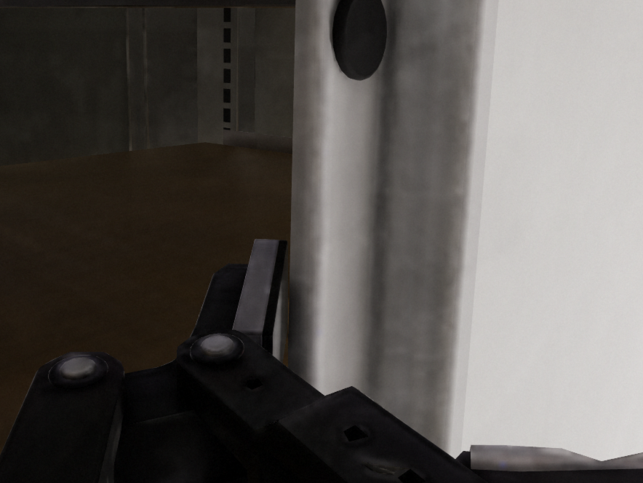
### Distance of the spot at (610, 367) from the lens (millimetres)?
286 millimetres.

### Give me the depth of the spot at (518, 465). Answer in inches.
3.7 inches.

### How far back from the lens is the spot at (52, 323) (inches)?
13.9 inches.

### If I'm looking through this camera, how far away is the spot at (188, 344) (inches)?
4.3 inches.

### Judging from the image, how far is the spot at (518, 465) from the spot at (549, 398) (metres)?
0.127 metres.

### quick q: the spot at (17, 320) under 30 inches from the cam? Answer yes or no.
Yes.

